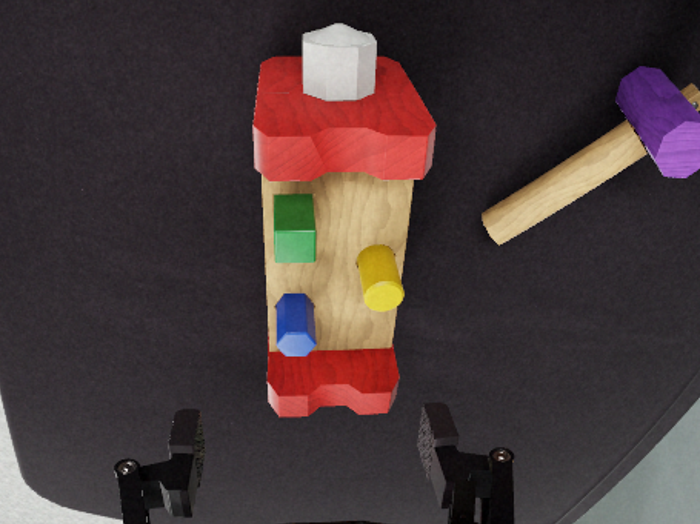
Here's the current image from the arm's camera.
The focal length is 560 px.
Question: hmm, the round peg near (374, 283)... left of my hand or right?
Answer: Right

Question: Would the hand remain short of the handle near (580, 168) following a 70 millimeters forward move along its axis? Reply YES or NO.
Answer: YES

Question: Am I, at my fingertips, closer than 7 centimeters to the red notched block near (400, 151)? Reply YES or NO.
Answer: NO

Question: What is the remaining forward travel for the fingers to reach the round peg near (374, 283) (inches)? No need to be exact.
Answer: Roughly 2 inches

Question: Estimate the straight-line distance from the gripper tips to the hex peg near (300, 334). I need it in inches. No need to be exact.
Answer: Roughly 2 inches

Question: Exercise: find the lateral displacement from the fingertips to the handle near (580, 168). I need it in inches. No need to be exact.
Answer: 5 inches right

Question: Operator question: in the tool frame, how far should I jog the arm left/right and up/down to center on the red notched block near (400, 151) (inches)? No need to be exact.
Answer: 1 inch right / 3 inches up

